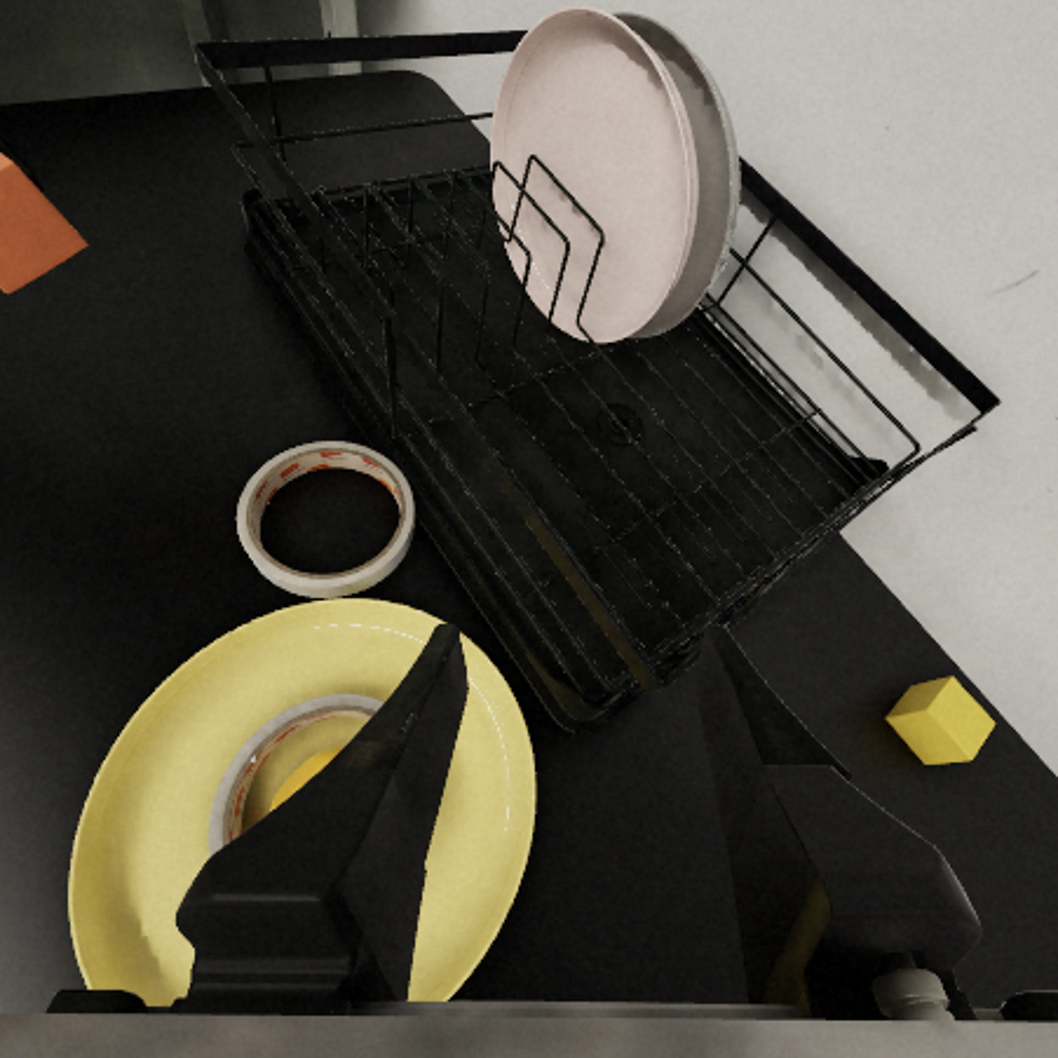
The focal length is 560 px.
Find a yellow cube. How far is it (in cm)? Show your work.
Pixel: (930, 726)
Edge pixels: (913, 750), (969, 694)
Size in the image = √((969 - 913)² + (750 - 694)²) = 79 px
Real size ≈ 4.8 cm
Depth = focal length · real size / size in the image = 560 · 4.8 / 79 = 34.0 cm
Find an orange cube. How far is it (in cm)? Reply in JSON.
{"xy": [8, 221], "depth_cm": 20.4}
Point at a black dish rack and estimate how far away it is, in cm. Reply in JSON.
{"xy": [493, 41], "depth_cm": 38.6}
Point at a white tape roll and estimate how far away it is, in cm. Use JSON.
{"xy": [231, 810], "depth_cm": 23.5}
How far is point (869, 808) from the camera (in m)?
0.087
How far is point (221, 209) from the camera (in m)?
0.415
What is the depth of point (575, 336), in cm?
41.3
